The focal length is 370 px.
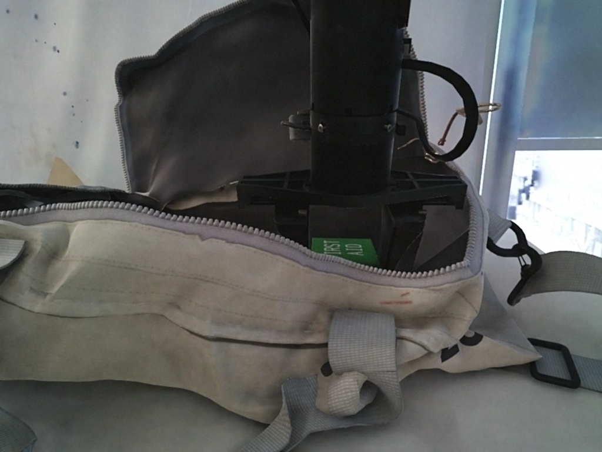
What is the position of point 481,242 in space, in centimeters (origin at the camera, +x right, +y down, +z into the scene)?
(12.2, 1.1, 24.9)

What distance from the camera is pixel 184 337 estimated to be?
0.194 meters

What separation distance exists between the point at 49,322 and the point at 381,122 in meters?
0.209

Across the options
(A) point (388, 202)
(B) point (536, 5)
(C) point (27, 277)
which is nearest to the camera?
(C) point (27, 277)

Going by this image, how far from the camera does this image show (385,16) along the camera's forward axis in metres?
0.197

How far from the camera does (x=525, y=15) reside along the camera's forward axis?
2.743 feet

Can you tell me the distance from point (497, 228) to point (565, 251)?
52 millimetres

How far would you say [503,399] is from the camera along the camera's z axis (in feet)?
0.753

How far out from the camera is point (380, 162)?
239 millimetres

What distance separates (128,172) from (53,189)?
0.112 meters

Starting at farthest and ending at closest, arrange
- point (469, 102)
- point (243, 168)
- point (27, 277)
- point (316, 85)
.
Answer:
point (243, 168) → point (316, 85) → point (469, 102) → point (27, 277)

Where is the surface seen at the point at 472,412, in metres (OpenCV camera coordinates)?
(0.103, 0.111, 0.220)

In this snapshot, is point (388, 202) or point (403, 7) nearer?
point (403, 7)

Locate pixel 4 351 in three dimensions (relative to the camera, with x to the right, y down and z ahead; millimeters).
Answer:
(-147, 62, 182)

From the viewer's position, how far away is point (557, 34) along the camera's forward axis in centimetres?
84.3

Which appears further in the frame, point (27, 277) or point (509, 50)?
point (509, 50)

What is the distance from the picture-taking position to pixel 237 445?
20.1 cm

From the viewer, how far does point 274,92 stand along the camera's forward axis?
15.86 inches

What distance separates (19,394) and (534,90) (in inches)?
42.27

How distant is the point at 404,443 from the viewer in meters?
0.200

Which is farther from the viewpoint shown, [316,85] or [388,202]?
[388,202]

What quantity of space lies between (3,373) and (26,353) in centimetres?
2.1

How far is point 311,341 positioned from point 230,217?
305 mm
